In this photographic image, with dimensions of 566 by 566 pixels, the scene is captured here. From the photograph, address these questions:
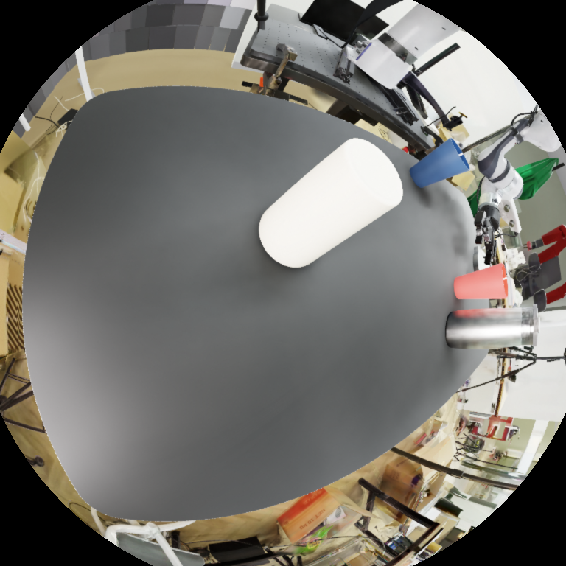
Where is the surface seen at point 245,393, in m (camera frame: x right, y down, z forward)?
(-0.043, 0.124, 0.216)

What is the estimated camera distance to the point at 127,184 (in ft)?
0.631

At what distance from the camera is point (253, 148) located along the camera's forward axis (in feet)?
0.867

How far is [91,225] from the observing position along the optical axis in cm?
17.0

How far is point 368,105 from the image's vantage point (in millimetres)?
378

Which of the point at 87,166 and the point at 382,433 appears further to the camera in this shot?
the point at 382,433

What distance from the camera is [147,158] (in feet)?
0.670

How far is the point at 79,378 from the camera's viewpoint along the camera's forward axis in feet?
0.470

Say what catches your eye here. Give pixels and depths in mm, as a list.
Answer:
- red cup (491, 281): 331 mm
- silver metal jug (474, 332): 320 mm
- blue cup (438, 164): 344 mm
- white cup (312, 213): 165 mm

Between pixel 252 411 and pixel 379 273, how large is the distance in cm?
27.2

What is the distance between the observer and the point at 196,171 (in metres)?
0.229

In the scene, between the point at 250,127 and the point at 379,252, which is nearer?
the point at 250,127

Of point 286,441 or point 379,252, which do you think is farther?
point 379,252

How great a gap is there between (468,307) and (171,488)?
0.800m

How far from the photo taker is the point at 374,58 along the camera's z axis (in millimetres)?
295

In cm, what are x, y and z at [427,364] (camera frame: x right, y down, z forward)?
(30.2, 17.0, 35.5)

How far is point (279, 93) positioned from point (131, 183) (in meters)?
1.087

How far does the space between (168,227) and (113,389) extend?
0.191 meters
